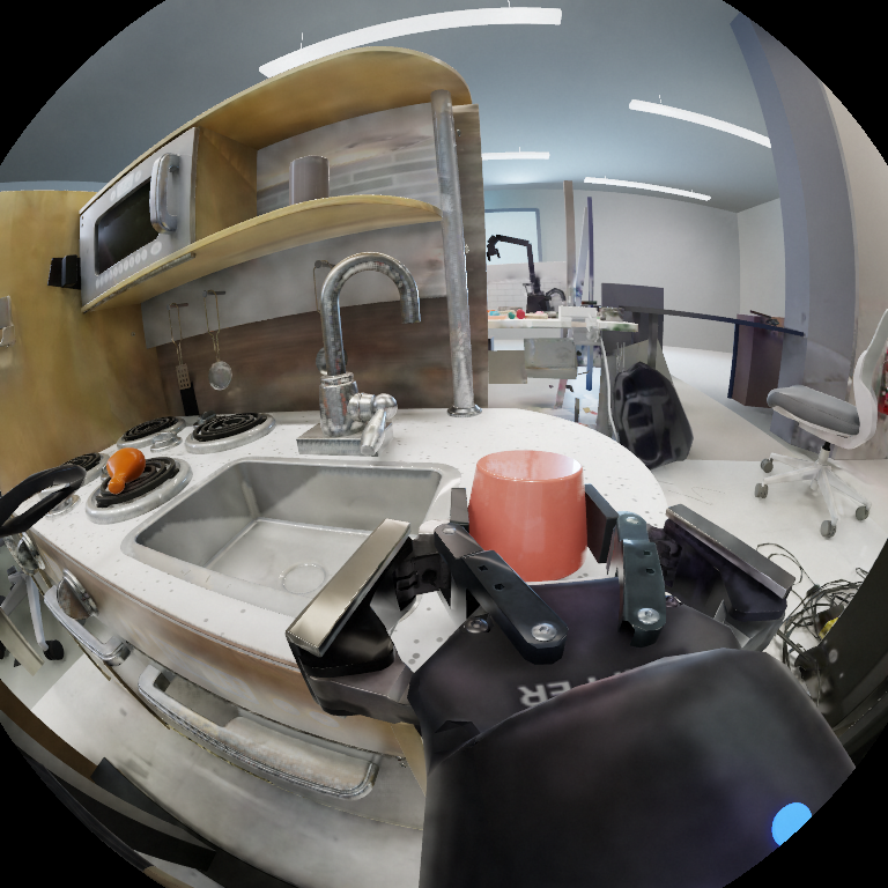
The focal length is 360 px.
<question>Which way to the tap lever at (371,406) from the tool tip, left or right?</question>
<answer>Left</answer>
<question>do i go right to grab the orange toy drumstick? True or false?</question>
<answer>False</answer>
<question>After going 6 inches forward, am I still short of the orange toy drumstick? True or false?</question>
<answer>False</answer>
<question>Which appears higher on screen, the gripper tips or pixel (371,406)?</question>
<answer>Pixel (371,406)</answer>
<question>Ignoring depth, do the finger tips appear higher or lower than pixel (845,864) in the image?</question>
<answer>Higher</answer>
